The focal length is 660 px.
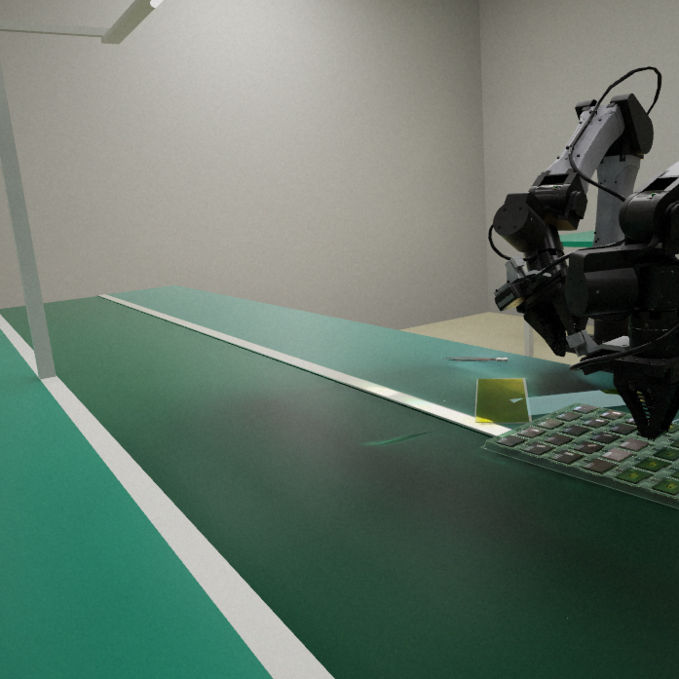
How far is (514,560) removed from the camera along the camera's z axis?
564 millimetres

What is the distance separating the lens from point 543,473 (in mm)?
732

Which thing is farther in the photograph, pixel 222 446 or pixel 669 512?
pixel 222 446

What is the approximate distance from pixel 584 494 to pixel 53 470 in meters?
0.653

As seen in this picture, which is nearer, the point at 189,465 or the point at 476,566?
the point at 476,566

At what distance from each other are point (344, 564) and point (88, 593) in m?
0.221

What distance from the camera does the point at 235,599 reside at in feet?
1.764

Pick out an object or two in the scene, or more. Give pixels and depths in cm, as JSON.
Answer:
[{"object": "clear plastic module tray", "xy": [574, 469], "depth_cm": 71.3}]

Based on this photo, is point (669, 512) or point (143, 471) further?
point (143, 471)

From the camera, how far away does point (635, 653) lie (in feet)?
1.445

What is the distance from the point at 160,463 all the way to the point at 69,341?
1093mm

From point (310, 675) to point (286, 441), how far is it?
1.542 feet

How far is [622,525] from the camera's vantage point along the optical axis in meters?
0.607

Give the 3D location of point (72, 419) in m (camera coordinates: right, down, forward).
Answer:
(-0.434, 0.130, 1.077)

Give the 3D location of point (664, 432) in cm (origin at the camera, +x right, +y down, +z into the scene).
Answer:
(39.0, 11.1, 77.8)

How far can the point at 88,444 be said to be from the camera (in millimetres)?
947

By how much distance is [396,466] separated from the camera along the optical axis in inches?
31.01

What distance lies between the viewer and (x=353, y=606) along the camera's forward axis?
520 millimetres
